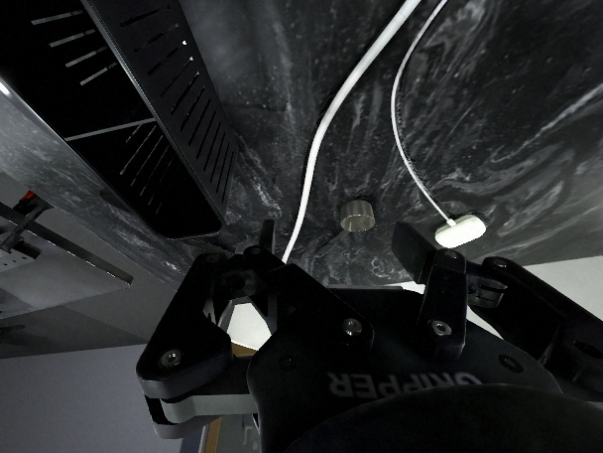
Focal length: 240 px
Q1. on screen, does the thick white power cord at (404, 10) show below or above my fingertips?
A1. above

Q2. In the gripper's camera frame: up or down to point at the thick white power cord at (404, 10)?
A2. up

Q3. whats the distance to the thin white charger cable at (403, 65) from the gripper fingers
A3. approx. 14.9 cm

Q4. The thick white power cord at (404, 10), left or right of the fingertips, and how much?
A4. right by 5.0 cm

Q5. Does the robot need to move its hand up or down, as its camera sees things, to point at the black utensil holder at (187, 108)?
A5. up

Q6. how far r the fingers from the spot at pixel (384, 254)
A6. approx. 27.9 cm

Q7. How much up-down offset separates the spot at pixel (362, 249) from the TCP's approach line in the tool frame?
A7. down by 13.6 cm

